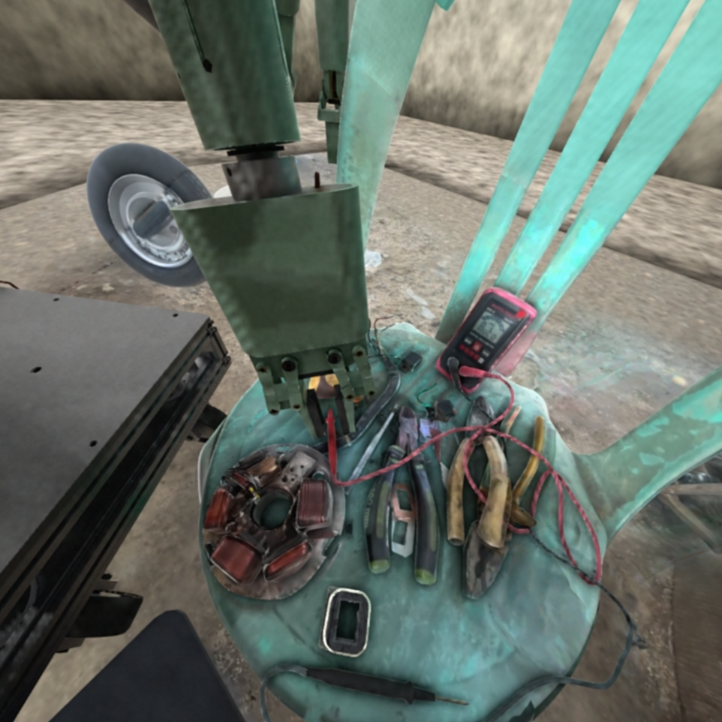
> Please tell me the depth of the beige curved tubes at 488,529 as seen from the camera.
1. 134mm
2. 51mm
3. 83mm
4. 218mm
4.
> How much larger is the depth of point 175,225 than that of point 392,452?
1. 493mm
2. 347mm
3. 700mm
3.
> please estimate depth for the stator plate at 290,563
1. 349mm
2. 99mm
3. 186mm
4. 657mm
3.
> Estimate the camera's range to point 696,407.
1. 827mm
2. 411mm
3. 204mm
3.
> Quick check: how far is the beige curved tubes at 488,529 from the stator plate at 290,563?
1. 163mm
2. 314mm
1.
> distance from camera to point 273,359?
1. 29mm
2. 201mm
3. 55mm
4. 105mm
2.
